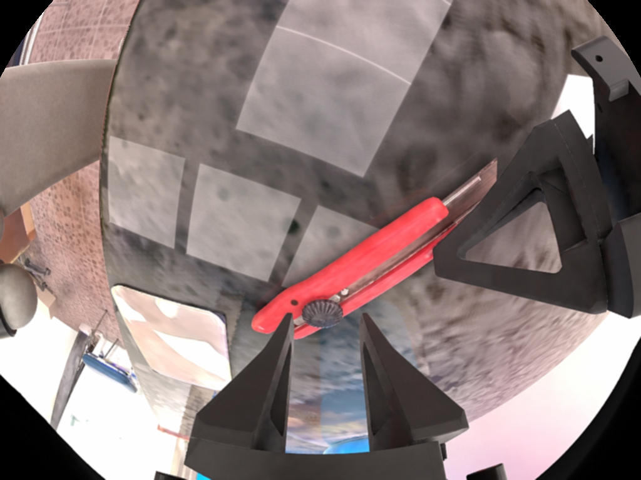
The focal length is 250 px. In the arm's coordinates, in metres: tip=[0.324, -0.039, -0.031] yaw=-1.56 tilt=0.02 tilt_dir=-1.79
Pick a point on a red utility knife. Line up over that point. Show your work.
Red utility knife: at (405, 249)
Going straight down, the gripper lands at: (326, 311)
Gap right in the picture ≈ 0.039 m
Gap up in the picture ≈ 0.038 m
Picture right, in the arm's axes = (cos(yaw), sin(yaw)) = (cos(-1.56), sin(-1.56)) = (0.011, -1.000)
Picture up, in the arm's axes = (-sin(yaw), cos(yaw)) = (1.000, 0.011)
Move = gap right · picture right + gap up · picture up = 0.039 · (0.011, -1.000) + 0.038 · (1.000, 0.011) = (0.038, -0.039) m
Goal = tip + move = (0.324, -0.039) + (0.038, -0.039) = (0.362, -0.078) m
Length of the move = √(0.038² + (-0.039)²) = 0.054 m
Already lined up (within 0.02 m)? 0.054 ≥ 0.02, so no
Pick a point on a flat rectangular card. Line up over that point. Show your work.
Flat rectangular card: at (168, 340)
Going straight down, the gripper lands at: (326, 311)
Gap right in the picture ≈ -0.136 m
Gap up in the picture ≈ -0.064 m
Picture right, in the arm's axes = (cos(yaw), sin(yaw)) = (cos(-1.56), sin(-1.56)) = (0.011, -1.000)
Picture up, in the arm's axes = (-sin(yaw), cos(yaw)) = (1.000, 0.011)
Move = gap right · picture right + gap up · picture up = -0.136 · (0.011, -1.000) + (-0.064) · (1.000, 0.011) = (-0.065, 0.135) m
Goal = tip + move = (0.324, -0.039) + (-0.065, 0.135) = (0.259, 0.096) m
Length of the move = √((-0.065)² + 0.135²) = 0.150 m
Already lined up (within 0.02 m)? 0.150 ≥ 0.02, so no
